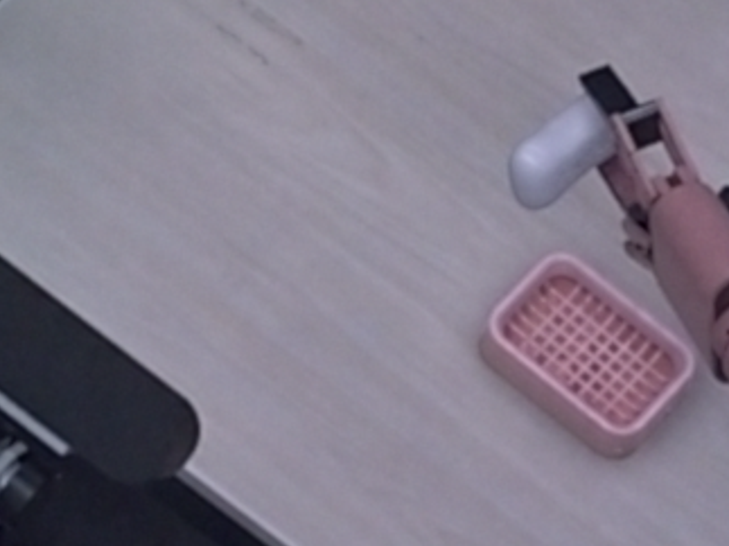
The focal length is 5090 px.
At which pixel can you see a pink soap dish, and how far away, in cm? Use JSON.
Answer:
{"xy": [574, 355], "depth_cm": 317.2}

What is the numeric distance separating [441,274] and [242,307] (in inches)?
5.10

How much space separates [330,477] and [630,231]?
0.280m

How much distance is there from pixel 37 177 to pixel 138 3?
5.71 inches

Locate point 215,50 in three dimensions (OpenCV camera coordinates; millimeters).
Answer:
(-95, -142, 3259)

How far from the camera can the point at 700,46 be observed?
3.309 m

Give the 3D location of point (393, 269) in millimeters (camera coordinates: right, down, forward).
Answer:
(18, -2, 3203)

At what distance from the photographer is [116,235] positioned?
3188 millimetres

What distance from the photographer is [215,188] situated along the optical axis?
3.213 metres

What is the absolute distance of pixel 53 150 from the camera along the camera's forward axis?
10.532ft

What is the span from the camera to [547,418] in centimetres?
316.8

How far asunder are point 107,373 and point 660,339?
0.927m

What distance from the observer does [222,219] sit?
10.509 ft

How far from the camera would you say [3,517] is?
7.607ft

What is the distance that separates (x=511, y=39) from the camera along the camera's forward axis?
3.292m
